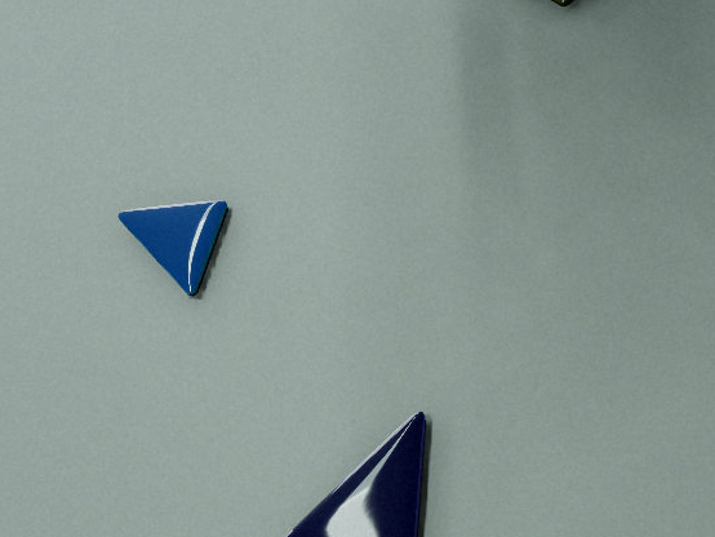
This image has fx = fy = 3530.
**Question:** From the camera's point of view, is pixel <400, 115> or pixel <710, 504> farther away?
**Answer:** Pixel <400, 115>

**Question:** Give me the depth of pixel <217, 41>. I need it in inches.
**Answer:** 34 inches

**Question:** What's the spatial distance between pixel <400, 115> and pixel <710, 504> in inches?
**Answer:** 6 inches

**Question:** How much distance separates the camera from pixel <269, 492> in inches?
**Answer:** 30 inches

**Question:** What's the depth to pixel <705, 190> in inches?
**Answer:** 30 inches

